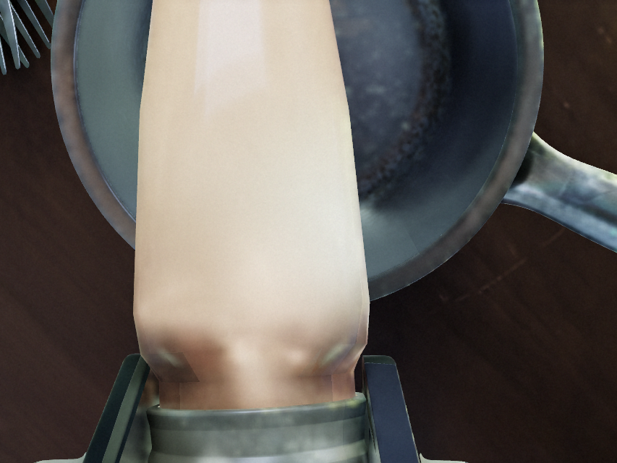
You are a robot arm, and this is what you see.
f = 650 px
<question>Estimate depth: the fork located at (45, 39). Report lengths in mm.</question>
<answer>About 261 mm.</answer>
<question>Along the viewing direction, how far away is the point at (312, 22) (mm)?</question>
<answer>About 121 mm.</answer>
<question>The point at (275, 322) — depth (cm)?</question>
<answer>About 10.8 cm.</answer>
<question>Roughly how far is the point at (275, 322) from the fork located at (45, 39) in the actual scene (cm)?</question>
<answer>About 20.5 cm.</answer>
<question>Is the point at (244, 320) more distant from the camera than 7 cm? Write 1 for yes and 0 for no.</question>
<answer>1</answer>
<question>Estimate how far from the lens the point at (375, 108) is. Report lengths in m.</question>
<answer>About 0.285 m.</answer>
